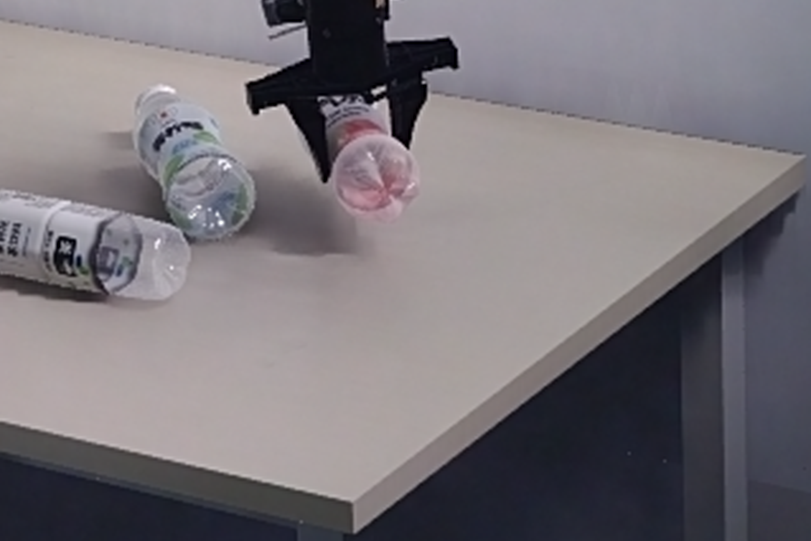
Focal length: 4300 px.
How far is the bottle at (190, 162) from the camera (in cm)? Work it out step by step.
Actual size ≈ 6.3 cm
Edges: (157, 181), (223, 145)
Size in pixels = √((223 - 157)² + (181 - 145)²) = 75 px
Depth = focal length × actual size / size in pixels = 4300 × 6.3 / 75 = 361.2 cm
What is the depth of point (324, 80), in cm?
327.5
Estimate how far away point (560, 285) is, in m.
3.245
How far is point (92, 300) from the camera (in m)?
3.285
